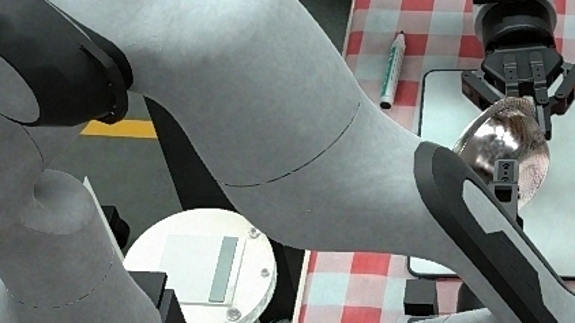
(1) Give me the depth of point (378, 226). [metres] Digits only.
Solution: 0.78
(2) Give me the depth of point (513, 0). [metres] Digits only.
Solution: 1.27
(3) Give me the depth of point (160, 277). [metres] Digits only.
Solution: 1.36
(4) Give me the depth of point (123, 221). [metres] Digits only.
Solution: 2.31
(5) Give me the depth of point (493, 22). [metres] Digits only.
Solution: 1.29
